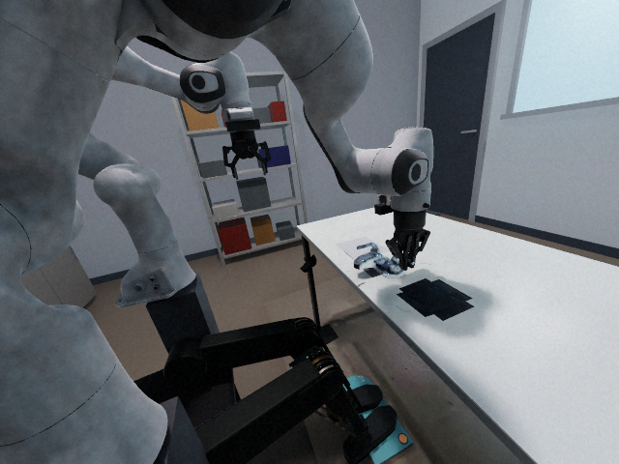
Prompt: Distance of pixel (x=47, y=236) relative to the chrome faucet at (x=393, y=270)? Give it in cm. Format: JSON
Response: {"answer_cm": 67.3}

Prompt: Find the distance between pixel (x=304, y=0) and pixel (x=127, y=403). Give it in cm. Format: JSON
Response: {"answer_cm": 51.6}

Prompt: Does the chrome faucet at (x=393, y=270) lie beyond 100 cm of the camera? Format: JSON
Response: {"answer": false}

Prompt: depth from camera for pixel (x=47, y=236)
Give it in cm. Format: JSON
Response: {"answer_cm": 23.8}

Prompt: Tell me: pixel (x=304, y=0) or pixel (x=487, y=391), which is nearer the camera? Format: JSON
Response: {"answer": "pixel (x=304, y=0)"}

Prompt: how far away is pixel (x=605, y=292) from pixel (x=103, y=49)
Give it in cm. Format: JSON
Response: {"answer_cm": 93.2}

